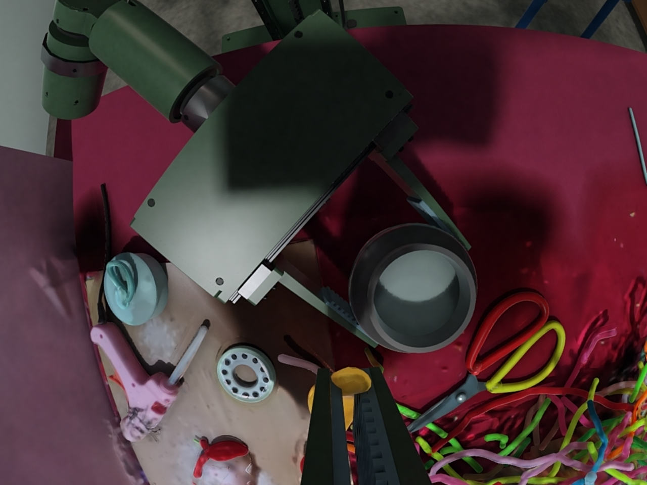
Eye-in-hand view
Find the difference in distance from the camera, the pink glue gun at (114, 345) versus the spot at pixel (281, 234). I need it in inches. Use a full sentence.
Answer: Relative to the spot at pixel (281, 234), the pink glue gun at (114, 345) is further back by 3.7 inches.
Need to know how much deeper the white spool at (260, 369) is than the spot at pixel (162, 64). I need it in inches. Use a full sentence.
Answer: Along the optical axis, the white spool at (260, 369) is offset behind the spot at pixel (162, 64) by 4.7 inches.
Depth to the scissors at (441, 408), please. I need it in inches. Use a full sentence.
Answer: The scissors at (441, 408) appears at a camera distance of 9.4 inches.
What's the z-distance of the spot at pixel (137, 298) from the camera (inches)? Use a full sentence.
Answer: The depth of the spot at pixel (137, 298) is 9.9 inches.
The spot at pixel (66, 294) or the grey jar at (397, 282): which one is nearer the camera? Use a full sentence.
Answer: In this photo, of the spot at pixel (66, 294) and the grey jar at (397, 282), the one closer to the camera is the grey jar at (397, 282).
